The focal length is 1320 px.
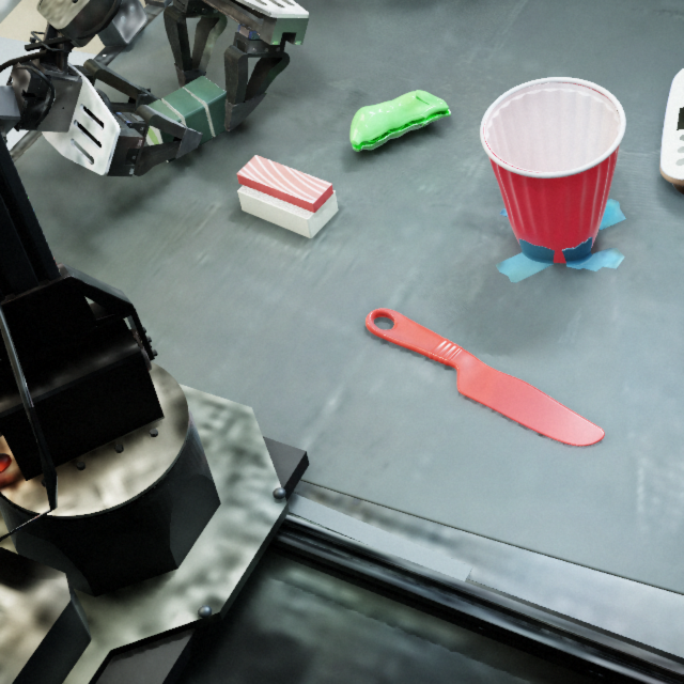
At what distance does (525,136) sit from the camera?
97.4cm

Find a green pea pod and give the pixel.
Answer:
(419, 106)

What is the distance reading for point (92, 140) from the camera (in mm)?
1020

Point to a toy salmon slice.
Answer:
(270, 173)

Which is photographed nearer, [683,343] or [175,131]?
[683,343]

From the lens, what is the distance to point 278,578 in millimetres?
834

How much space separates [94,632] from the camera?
779 mm

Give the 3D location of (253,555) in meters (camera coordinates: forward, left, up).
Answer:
(0.802, 0.054, -0.129)

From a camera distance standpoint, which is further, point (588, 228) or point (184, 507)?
point (588, 228)

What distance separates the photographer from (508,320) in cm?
95.3

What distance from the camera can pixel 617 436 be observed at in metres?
0.873

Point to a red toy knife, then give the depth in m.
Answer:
[538,404], 0.895 m

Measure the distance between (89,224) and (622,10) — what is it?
51.0cm

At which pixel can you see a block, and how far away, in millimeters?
[271, 211], 1039 millimeters

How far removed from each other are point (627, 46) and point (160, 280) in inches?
17.99

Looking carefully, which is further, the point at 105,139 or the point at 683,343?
the point at 105,139

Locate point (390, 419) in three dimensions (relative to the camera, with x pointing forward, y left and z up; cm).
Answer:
(90.6, -3.3, -5.3)

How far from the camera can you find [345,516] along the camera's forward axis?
33.73 inches

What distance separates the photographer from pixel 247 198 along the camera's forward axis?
1.048m

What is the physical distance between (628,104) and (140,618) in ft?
1.955

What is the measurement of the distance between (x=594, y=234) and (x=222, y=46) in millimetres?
434
